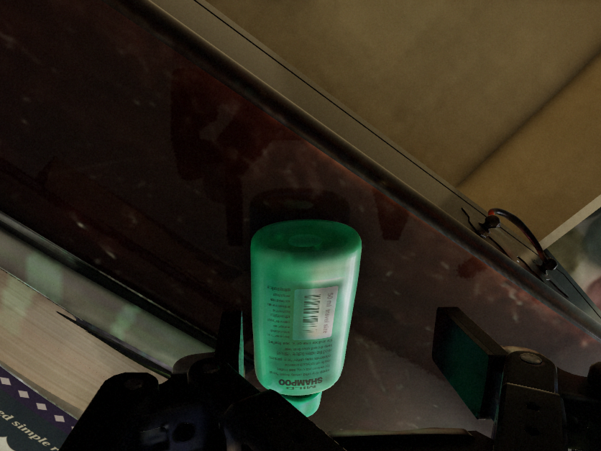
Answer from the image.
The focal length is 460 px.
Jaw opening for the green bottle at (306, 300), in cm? Just about 3.9 centimeters.
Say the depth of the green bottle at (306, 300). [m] About 0.165 meters.
